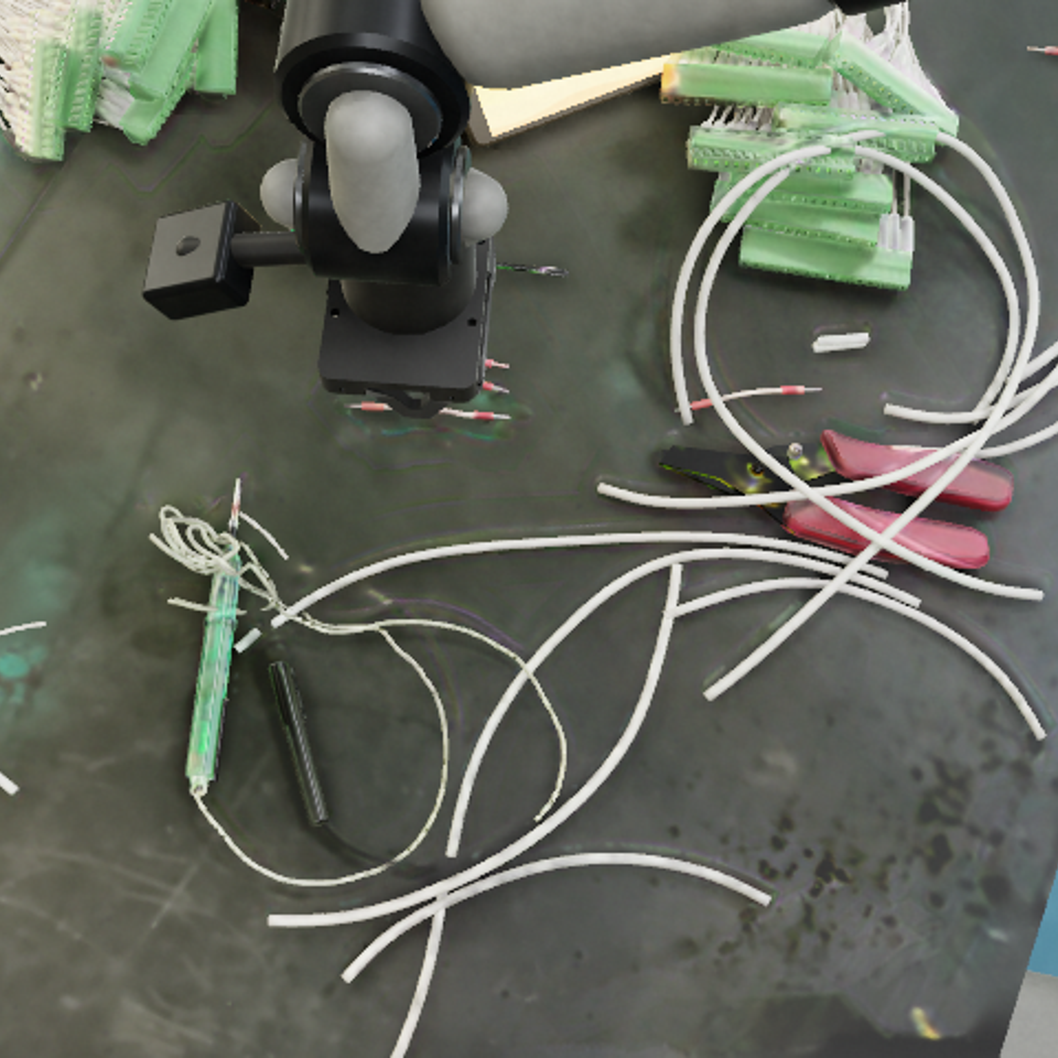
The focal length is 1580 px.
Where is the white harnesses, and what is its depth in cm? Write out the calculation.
Position in the image: (34, 47)
Edges: (39, 8), (39, 160)
Span in pixels = 160 - 8 = 152 px
Physical span ≈ 7.9 cm
Distance = focal length × physical span / span in pixels = 1580 × 7.9 / 152 = 82.1 cm
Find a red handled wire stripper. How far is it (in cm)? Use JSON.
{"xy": [799, 457], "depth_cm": 76.9}
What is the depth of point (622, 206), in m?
0.830
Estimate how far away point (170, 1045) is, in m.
0.665
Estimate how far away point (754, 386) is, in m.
0.790
